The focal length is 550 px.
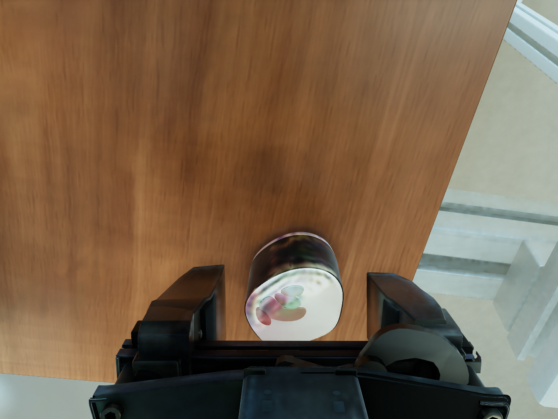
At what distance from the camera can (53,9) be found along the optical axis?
169mm

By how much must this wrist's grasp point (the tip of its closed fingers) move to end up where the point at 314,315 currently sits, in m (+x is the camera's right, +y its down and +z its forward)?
(0.006, 0.006, 0.001)

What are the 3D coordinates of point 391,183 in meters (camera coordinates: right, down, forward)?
(0.041, -0.009, 0.203)

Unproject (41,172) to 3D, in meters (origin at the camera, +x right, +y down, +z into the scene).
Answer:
(-0.085, -0.013, 0.199)

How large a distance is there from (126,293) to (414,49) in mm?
147

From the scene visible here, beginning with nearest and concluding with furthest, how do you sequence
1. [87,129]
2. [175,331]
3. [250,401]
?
1. [250,401]
2. [175,331]
3. [87,129]

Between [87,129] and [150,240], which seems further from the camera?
[150,240]

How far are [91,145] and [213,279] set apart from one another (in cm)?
6.4

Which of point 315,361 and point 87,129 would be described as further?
point 87,129

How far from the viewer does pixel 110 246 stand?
0.22 meters

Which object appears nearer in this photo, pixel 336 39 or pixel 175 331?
pixel 175 331

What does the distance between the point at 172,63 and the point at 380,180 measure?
0.08 m

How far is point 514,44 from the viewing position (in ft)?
2.27

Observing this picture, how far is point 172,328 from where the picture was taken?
146mm

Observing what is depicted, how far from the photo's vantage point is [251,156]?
19.7cm

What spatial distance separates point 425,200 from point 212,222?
0.265 ft

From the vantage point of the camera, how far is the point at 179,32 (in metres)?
0.17

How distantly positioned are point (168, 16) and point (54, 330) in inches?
5.82

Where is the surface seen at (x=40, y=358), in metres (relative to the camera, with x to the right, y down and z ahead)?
(-0.108, 0.068, 0.252)

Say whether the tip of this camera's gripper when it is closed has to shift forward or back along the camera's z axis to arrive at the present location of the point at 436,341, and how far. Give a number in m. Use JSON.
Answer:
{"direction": "back", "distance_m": 0.058}

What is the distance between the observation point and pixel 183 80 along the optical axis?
18.1cm

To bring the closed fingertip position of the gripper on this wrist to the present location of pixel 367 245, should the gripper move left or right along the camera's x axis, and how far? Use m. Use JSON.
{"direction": "right", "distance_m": 0.029}

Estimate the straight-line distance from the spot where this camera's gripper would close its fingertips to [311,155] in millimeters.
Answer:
52

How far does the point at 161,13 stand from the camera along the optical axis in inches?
6.67

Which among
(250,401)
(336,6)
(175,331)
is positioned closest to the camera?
(250,401)

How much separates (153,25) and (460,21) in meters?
0.10

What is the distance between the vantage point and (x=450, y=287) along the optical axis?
0.26 m
